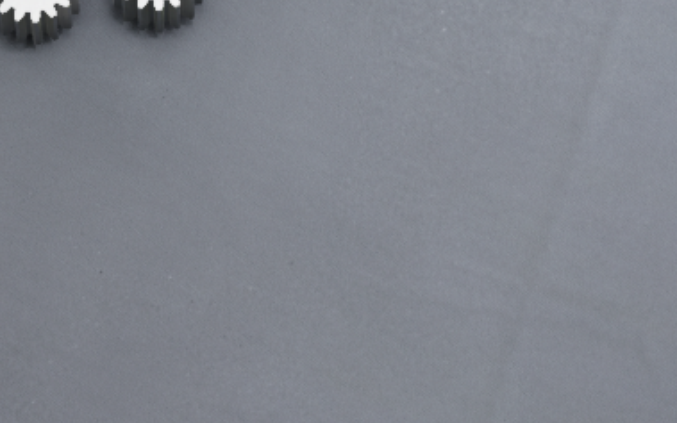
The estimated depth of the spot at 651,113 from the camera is 1.95 m.
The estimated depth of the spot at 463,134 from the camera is 1.95 m.
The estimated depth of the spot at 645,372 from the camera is 1.91 m.
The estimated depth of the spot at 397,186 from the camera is 1.94 m.
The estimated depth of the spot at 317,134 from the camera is 1.95 m.
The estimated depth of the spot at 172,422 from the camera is 1.90 m.
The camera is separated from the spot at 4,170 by 1.94 m.
